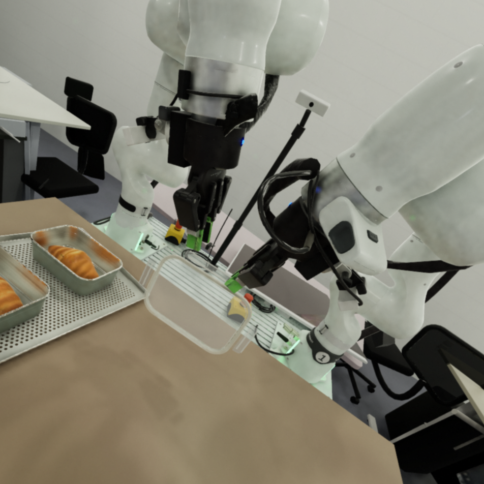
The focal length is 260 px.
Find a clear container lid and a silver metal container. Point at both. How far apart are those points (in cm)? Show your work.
Clear container lid: pixel (210, 321), depth ≈ 47.9 cm
Silver metal container: pixel (98, 256), depth ≈ 67.1 cm
Difference across the image ≈ 31.3 cm
Depth difference = 67.1 − 47.9 = 19.2 cm
Total distance = √(difference across the image² + depth difference²) = √(31.3² + 19.2²) = 36.7 cm
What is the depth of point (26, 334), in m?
0.469
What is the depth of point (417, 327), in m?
0.692
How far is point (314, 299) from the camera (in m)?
1.359
